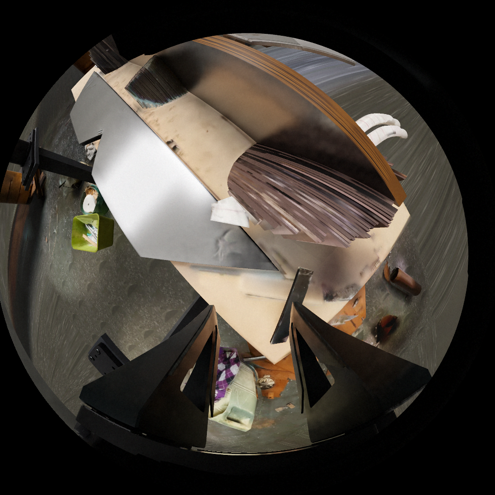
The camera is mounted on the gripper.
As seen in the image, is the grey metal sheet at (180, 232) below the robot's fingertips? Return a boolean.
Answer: False
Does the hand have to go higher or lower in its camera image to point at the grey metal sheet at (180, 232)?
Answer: up
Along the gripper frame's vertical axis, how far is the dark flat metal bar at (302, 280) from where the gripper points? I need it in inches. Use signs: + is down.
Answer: 0.6
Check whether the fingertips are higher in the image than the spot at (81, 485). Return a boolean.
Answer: True
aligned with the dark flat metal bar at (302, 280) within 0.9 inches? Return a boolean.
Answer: False
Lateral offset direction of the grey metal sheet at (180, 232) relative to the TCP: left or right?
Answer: left
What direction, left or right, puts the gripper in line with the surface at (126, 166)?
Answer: left
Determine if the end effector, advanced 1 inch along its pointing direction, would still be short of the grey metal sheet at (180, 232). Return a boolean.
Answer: True
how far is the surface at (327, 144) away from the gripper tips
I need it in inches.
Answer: 4.2
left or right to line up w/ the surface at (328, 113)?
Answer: right
